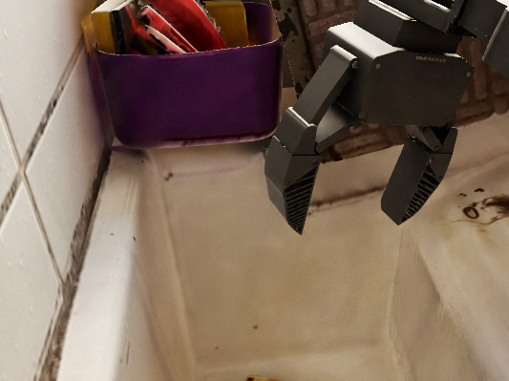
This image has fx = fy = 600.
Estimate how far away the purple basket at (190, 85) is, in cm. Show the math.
Real size ≈ 15.8 cm
Edges: (107, 106), (282, 63)
Apparent size = √((282 - 107)² + (106 - 63)²) = 180 px
Distance = focal length × real size / apparent size = 600 × 15.8 / 180 = 52.7 cm
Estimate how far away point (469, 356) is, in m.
0.488
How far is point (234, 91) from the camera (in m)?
0.519
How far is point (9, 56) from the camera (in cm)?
34.1
